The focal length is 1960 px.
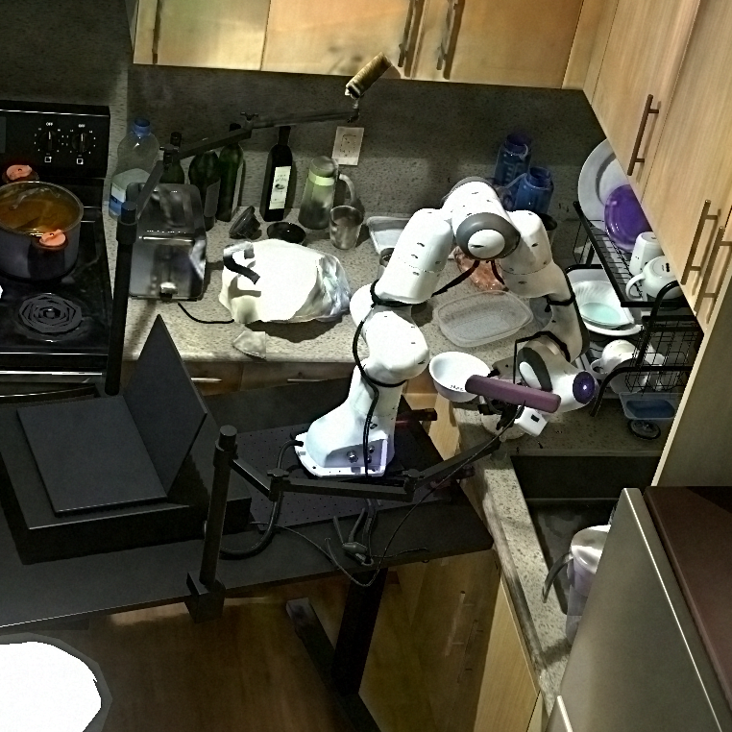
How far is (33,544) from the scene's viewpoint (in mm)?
3962

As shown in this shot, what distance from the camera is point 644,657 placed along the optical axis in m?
3.069

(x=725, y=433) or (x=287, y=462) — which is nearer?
(x=725, y=433)

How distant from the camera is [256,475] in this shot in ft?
12.194

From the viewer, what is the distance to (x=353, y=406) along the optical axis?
4.251 metres

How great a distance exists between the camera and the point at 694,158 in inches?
158.47

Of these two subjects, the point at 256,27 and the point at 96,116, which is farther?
the point at 96,116

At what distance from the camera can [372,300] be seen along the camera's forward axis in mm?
4113

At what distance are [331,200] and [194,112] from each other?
1.383 ft

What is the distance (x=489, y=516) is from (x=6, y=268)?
4.203 ft

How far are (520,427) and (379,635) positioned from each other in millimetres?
1108

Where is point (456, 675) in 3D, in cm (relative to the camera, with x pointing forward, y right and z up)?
(463.5, 21.5, -73.2)

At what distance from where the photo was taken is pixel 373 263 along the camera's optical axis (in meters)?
4.998

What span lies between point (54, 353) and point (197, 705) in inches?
40.63

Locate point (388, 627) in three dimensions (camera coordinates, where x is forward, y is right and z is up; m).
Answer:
(5.213, 0.060, -0.696)

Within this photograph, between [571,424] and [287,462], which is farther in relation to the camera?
[571,424]

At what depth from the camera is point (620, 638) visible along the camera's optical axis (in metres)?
3.174

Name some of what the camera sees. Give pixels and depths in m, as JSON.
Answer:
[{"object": "black dish rack", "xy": [610, 275], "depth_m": 4.522}, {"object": "black open box", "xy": [113, 472], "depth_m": 4.078}, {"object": "white bag", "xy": [252, 296], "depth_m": 4.656}, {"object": "cabinet door", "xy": [654, 23], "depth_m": 4.245}]
